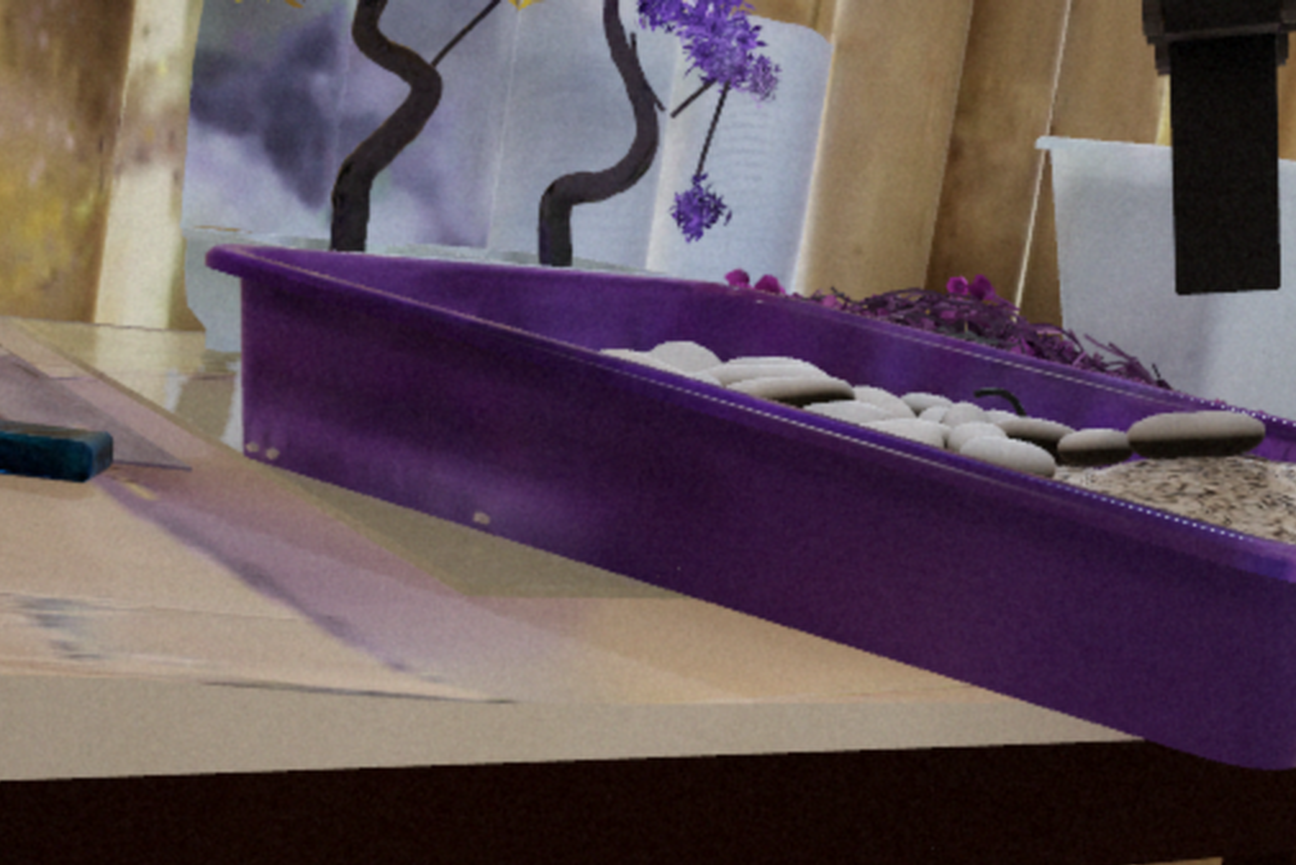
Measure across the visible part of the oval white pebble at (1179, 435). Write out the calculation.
True span: about 3.3 cm
Edge pixels: (1126, 435), (1264, 435)
Span in pixels = 1264 - 1126 = 138 px
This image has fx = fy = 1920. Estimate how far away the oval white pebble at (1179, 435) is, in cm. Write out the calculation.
Distance = focal length * true span / span in pixels = 1920 * 3.3 / 138 = 45.9 cm
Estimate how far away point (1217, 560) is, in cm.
31.5
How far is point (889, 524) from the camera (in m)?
0.364
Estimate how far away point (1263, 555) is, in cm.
31.1
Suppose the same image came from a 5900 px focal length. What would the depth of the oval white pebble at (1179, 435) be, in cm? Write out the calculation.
Distance = focal length * true span / span in pixels = 5900 * 3.3 / 138 = 141.1 cm
